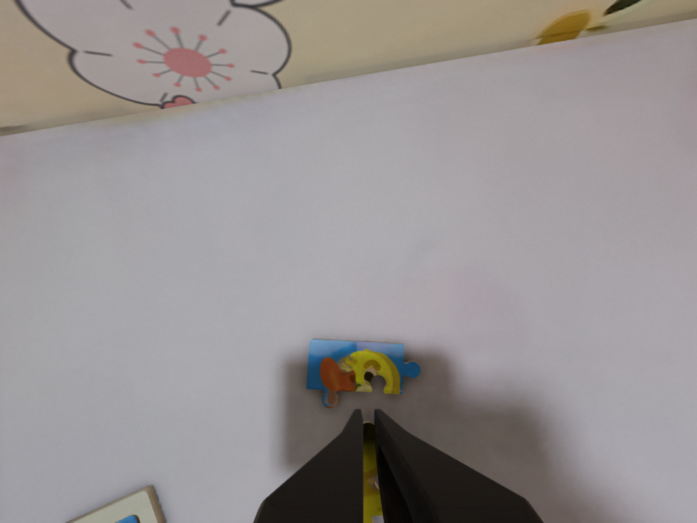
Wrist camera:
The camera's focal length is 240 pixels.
How far from the spot at pixel (610, 340) is the spot at pixel (284, 426), in centimetres?
Answer:
20.8 centimetres
I'd like the distance from the camera to the spot at pixel (406, 346). (Unit: centimetres)
Answer:
14.9 centimetres
How far is the spot at pixel (610, 340) from where the picture was taken, in centimetres?
Answer:
14.9 centimetres
